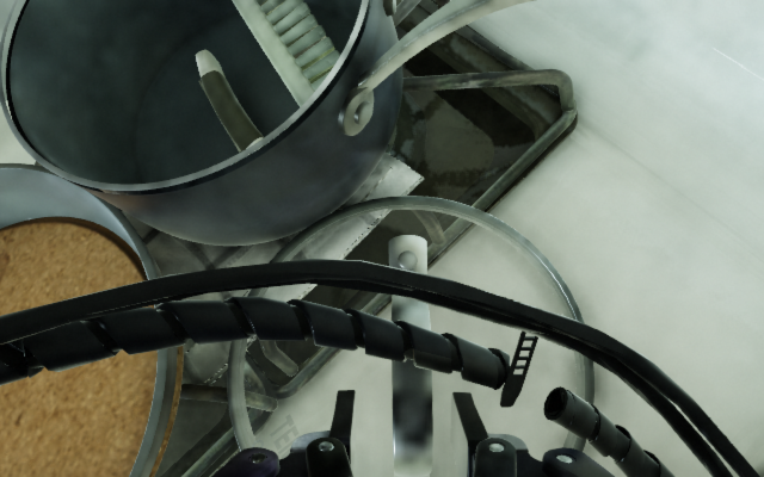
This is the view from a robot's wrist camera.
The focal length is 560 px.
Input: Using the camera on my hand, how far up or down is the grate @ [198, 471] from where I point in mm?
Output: down: 61 mm
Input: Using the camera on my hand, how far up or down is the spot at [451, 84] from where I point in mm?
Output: up: 131 mm
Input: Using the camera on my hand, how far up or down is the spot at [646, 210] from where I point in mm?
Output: up: 67 mm
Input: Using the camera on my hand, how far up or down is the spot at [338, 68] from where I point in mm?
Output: up: 127 mm
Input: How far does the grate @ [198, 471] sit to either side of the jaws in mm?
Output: left: 100 mm
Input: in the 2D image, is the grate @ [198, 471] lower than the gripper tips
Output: yes
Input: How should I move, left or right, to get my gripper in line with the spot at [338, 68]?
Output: left
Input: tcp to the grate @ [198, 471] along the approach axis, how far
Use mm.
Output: 56 mm
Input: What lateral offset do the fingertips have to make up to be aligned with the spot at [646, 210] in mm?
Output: right: 125 mm
